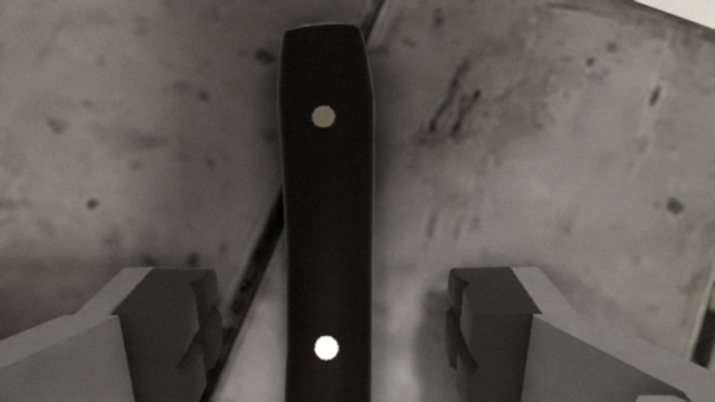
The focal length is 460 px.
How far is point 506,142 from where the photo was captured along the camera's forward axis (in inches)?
3.74

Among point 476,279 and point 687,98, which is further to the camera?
point 687,98

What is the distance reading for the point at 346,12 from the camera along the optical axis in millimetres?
99

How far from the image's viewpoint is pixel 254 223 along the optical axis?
9.3 cm

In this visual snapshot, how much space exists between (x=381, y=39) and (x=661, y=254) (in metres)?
0.07

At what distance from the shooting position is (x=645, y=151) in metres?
0.10

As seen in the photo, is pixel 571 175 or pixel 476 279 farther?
pixel 571 175

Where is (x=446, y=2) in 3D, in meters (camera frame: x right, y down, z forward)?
(0.019, -0.043, 0.099)

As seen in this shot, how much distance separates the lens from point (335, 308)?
0.08 meters

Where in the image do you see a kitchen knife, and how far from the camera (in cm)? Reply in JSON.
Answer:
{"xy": [316, 271], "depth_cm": 8.0}

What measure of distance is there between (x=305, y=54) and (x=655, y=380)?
71 millimetres

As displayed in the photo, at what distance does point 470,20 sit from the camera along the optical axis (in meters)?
0.10

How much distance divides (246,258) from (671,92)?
94 millimetres

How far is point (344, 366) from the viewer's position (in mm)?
78

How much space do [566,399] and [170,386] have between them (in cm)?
5.6

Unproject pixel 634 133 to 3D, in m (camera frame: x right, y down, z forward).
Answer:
(0.057, -0.014, 0.095)

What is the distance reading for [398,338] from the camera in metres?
0.09
